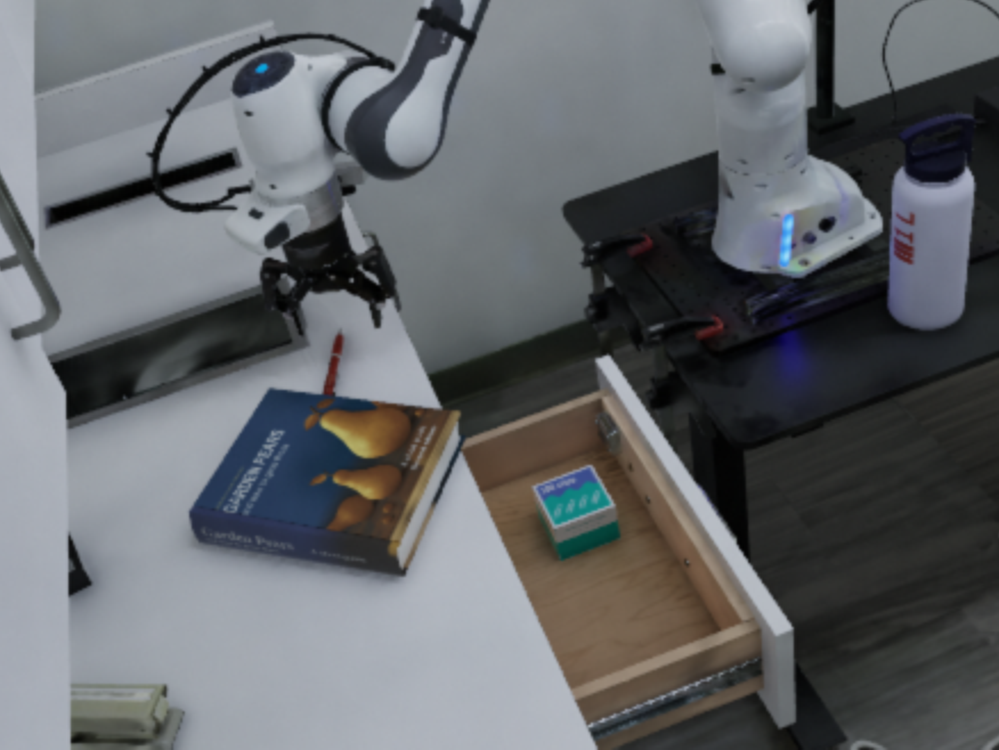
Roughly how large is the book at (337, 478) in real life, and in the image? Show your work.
True size: about 24.1 cm
Endpoints: (223, 459), (440, 495)
Apparent size = sqrt((440 - 223)^2 + (495 - 459)^2) = 220 px
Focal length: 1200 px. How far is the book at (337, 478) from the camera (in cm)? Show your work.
Distance from the camera = focal length * true size / apparent size = 1200 * 24.1 / 220 = 131.5 cm
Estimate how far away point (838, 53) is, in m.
2.440
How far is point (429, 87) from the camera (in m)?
1.187
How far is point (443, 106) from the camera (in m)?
1.206
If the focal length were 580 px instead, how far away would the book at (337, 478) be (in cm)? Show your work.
Distance from the camera = focal length * true size / apparent size = 580 * 24.1 / 220 = 63.5 cm
